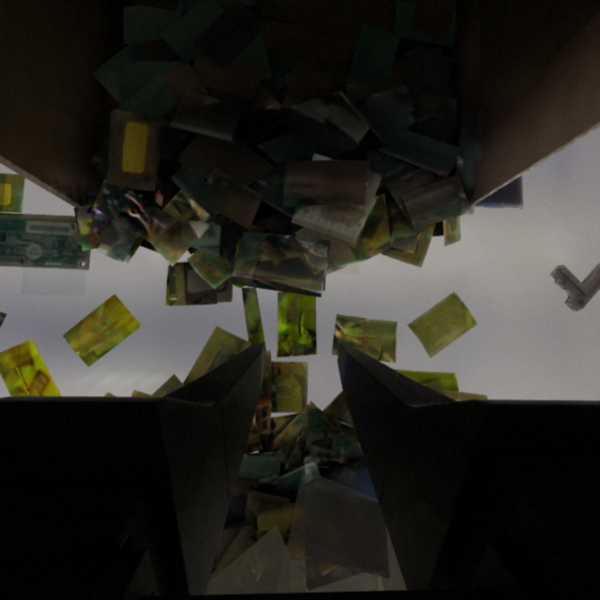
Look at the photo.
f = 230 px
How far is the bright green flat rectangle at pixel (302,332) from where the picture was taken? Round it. 6 inches
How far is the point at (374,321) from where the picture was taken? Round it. 6 inches
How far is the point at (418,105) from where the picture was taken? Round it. 6 inches
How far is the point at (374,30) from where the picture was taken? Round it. 6 inches
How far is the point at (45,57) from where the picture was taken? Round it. 5 inches
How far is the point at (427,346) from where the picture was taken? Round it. 6 inches
